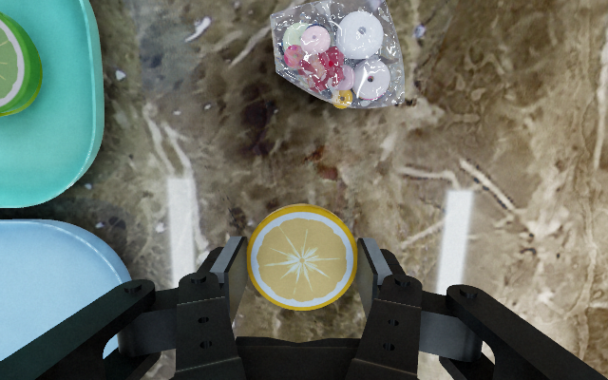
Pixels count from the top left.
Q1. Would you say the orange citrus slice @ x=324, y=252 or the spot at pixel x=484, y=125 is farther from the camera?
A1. The spot at pixel x=484, y=125.

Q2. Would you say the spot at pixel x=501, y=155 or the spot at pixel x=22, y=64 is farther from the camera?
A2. The spot at pixel x=501, y=155.

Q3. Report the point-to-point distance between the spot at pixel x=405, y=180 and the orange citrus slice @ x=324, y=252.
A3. ~0.071 metres.

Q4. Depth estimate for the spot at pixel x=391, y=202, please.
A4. ~0.196 metres.

